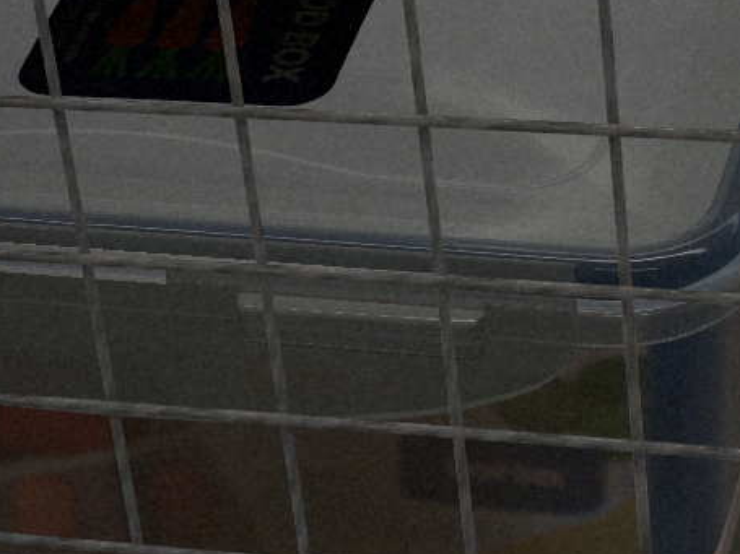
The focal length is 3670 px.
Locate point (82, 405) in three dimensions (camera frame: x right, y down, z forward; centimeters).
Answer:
(-4.1, 1.8, 52.0)

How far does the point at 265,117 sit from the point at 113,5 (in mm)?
103

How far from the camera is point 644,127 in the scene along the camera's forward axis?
47.1 cm

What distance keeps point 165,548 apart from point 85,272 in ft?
0.158

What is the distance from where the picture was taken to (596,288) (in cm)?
48.7

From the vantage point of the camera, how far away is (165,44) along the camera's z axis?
569 mm

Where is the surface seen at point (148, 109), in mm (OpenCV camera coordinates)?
(-29, -22, 487)

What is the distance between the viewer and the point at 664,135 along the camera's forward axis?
18.52 inches

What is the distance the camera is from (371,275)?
0.495 m

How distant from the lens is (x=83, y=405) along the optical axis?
520 mm

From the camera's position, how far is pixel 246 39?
568mm

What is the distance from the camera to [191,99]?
1.819ft

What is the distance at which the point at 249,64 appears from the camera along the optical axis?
0.561 m

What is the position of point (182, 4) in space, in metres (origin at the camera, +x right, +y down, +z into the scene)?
(-0.029, -0.043, 0.579)
